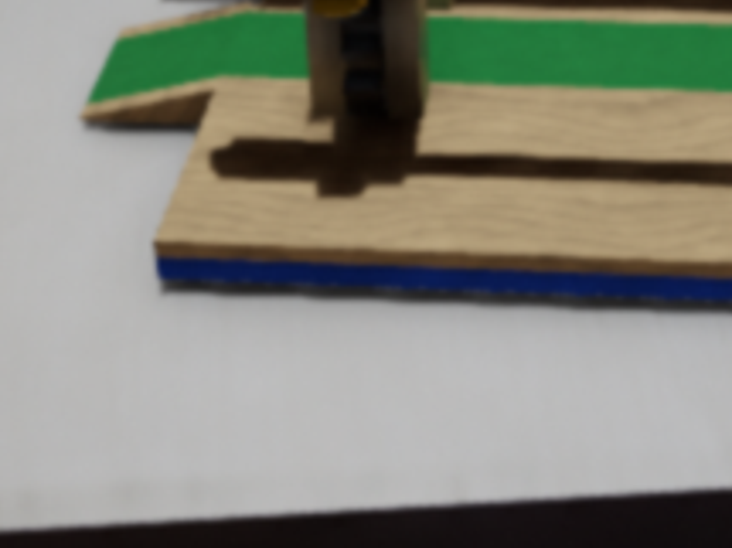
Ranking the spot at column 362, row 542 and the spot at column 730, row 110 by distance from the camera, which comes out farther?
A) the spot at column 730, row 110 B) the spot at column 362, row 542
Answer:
A
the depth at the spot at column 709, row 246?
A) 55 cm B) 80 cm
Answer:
A
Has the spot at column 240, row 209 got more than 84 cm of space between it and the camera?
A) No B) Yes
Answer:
A
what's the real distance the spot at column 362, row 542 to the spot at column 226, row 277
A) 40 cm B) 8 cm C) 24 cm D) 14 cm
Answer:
B
